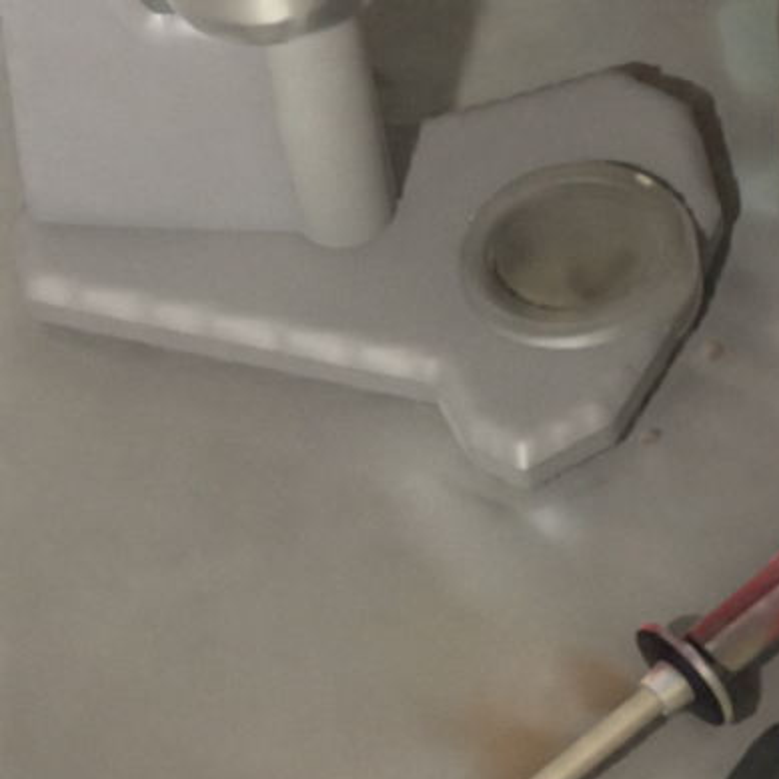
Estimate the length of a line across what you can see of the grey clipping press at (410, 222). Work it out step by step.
True size ≈ 29.8 cm
Endpoints: (10, 83), (692, 321)
Size in the image = √((692 - 10)² + (321 - 83)²) = 722 px
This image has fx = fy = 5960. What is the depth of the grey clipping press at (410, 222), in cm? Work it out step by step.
Distance from the camera = focal length × true size / size in the image = 5960 × 29.8 / 722 = 246.0 cm
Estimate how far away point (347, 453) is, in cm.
247.2
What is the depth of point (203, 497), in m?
2.464
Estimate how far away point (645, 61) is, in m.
2.591
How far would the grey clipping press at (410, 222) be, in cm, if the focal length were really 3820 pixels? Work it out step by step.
Distance from the camera = focal length × true size / size in the image = 3820 × 29.8 / 722 = 157.7 cm
